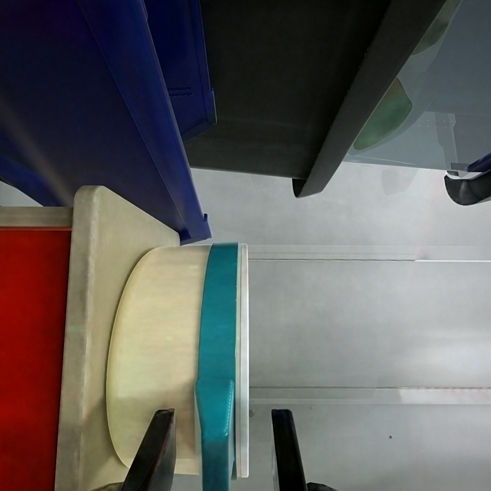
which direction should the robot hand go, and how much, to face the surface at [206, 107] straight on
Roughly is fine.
Move 3 centimeters left and 17 centimeters up to align with the surface at [206, 107].

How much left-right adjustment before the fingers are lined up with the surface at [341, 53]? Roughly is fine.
Should be 9 centimeters right.

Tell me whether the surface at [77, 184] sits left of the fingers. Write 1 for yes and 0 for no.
1

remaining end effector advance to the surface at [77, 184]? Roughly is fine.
About 10 centimeters along the axis.

